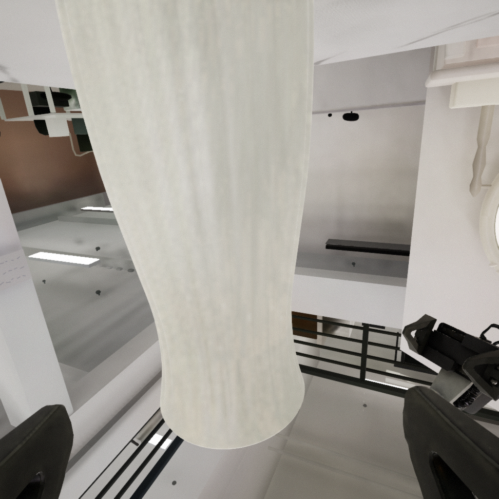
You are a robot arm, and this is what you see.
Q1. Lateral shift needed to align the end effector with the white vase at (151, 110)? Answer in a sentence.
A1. Compared with the fingertips, the white vase sits off to the side by 0.025 metres to the left.

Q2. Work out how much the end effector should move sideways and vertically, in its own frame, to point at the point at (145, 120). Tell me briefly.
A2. Shift 0.027 metres to the left and 0.070 metres up.

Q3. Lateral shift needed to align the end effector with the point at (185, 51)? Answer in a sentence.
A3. Compared with the fingertips, the point at (185, 51) sits off to the side by 0.013 metres to the left.

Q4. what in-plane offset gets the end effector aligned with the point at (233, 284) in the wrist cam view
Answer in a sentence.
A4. Aligning the claw with the point at (233, 284) in the end effector's frame takes 0.001 metres to the left and 0.012 metres up.

